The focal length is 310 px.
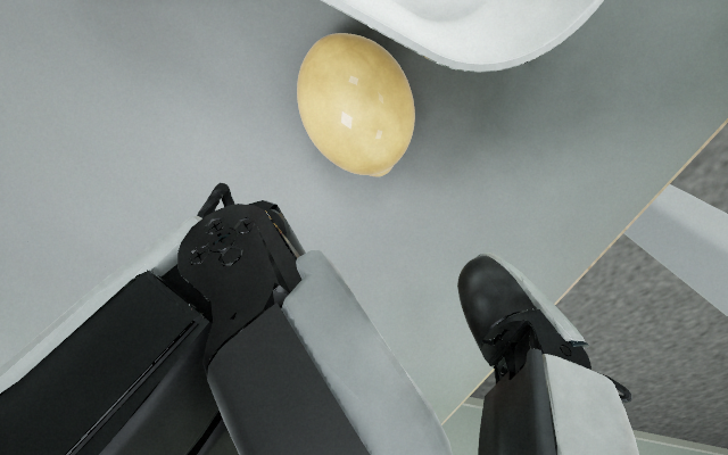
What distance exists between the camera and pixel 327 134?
0.167 m

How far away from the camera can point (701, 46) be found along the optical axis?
0.640 ft

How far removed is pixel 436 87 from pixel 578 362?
17.9 centimetres

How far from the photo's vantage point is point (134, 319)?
0.042 meters

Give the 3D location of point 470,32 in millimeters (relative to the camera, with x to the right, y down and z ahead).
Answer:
(53, -98, 155)

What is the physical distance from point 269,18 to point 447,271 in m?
0.245

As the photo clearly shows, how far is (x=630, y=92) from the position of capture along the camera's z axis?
210mm

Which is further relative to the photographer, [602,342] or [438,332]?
[602,342]

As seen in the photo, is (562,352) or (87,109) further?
(87,109)

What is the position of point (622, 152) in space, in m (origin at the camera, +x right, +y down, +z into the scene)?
(0.195, -0.056, 0.233)

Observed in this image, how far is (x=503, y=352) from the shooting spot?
0.117 m

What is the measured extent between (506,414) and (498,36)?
0.149 metres

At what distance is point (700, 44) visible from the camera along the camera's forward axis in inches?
7.67

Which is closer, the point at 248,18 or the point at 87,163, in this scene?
the point at 248,18

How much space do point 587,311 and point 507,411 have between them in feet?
5.640

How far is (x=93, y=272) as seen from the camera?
0.303 meters

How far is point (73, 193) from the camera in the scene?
25.6 centimetres
